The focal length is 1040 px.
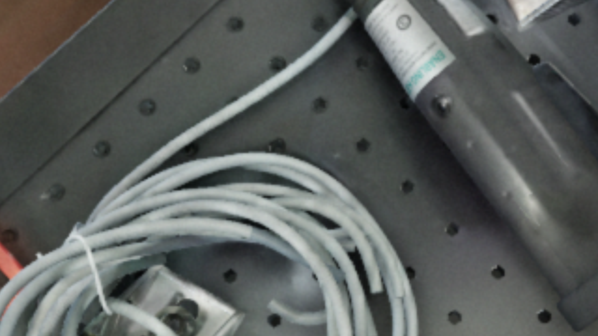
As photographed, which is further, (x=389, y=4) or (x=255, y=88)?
(x=255, y=88)

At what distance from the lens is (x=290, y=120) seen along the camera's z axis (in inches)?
17.11

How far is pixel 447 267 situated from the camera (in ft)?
1.356

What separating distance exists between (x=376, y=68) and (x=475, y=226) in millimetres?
79

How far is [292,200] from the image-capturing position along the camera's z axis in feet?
1.344

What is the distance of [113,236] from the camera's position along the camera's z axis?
379 millimetres

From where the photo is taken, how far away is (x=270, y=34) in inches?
17.51

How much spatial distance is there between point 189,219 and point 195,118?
6.4 centimetres

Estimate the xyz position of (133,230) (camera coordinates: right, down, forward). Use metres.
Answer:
(-0.059, 0.023, 0.382)

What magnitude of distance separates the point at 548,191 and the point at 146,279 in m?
0.157

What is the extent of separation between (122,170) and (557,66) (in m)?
0.185

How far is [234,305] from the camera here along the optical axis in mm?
417

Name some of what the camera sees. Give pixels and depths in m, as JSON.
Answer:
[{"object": "enabling switch", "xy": [555, 144], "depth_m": 0.383}]

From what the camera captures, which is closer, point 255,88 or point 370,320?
point 370,320

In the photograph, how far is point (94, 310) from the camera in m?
0.389

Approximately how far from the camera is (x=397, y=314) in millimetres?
401

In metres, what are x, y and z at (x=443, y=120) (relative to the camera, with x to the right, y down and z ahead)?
(0.056, -0.019, 0.403)

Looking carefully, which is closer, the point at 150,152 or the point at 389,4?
the point at 389,4
